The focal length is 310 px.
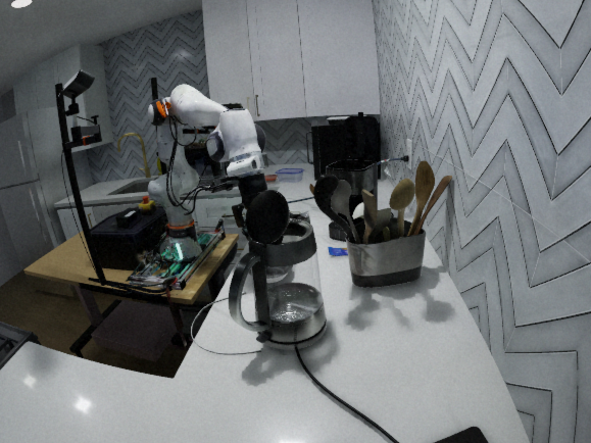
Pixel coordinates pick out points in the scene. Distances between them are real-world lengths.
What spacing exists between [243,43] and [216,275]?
1.45 metres

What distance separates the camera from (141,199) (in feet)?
6.19

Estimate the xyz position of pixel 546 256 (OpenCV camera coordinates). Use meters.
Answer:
(0.370, 0.052, 0.342)

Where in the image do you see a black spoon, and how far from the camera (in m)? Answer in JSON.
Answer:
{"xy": [328, 188], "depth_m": 0.591}

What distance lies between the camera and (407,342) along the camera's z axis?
56.9 cm

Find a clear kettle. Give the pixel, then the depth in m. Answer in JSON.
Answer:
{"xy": [275, 254], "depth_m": 0.520}

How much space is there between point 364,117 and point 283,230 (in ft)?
2.20

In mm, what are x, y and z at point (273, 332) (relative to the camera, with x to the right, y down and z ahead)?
(-44, 220, 579)

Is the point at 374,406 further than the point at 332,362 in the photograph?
No

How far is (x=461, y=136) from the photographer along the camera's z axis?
645 millimetres

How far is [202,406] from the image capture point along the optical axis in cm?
45.6

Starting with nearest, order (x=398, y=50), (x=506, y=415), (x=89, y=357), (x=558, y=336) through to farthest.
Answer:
(x=558, y=336)
(x=506, y=415)
(x=398, y=50)
(x=89, y=357)

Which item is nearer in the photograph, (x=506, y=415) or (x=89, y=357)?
(x=506, y=415)

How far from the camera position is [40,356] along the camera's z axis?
0.53 meters

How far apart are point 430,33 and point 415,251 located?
0.65m

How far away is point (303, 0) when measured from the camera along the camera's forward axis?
5.187ft

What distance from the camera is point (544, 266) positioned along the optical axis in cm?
34.6

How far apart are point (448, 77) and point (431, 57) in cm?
15.4

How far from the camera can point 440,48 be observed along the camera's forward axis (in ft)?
2.24
